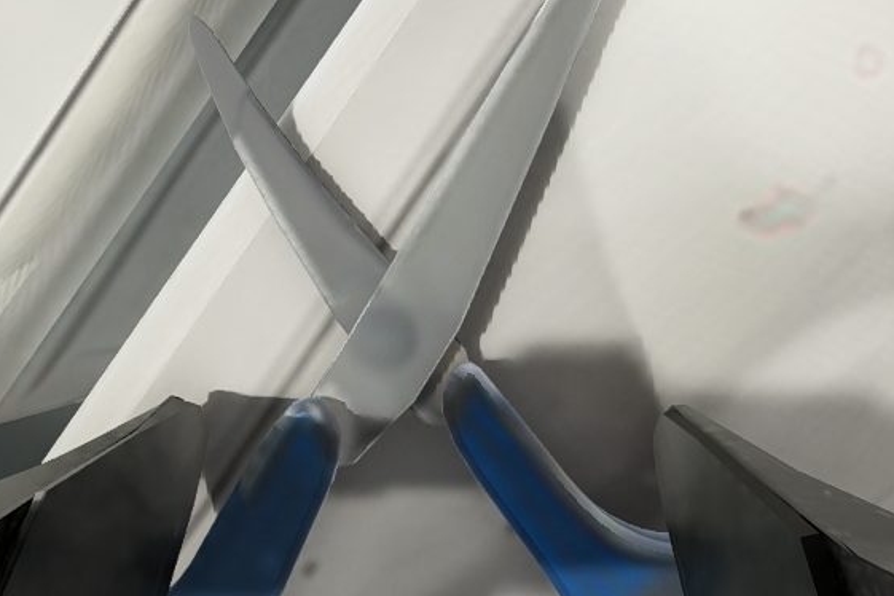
> Which is more near to the fingers, the spot at column 477, row 113 or the blue handled scissors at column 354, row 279?
(A) the spot at column 477, row 113
(B) the blue handled scissors
(B)
> Which is more near to the fingers, the spot at column 209, row 32 or the spot at column 260, row 166?
(A) the spot at column 209, row 32
(B) the spot at column 260, row 166
(B)
